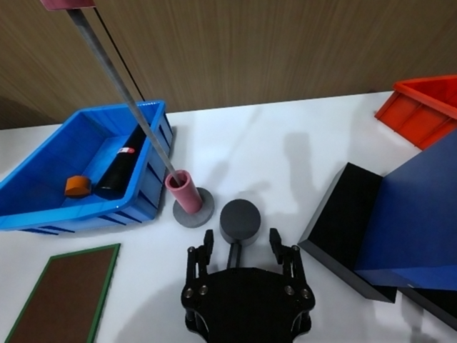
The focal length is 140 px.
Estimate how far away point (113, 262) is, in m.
0.172
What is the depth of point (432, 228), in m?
0.091
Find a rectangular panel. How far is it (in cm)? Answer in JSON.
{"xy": [63, 318], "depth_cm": 14.3}
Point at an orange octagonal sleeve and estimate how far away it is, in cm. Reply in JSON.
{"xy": [83, 187], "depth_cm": 21.9}
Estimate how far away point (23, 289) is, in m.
0.163
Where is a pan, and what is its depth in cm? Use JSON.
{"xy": [238, 222], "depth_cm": 17.0}
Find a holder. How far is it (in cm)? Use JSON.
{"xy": [198, 201], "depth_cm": 18.7}
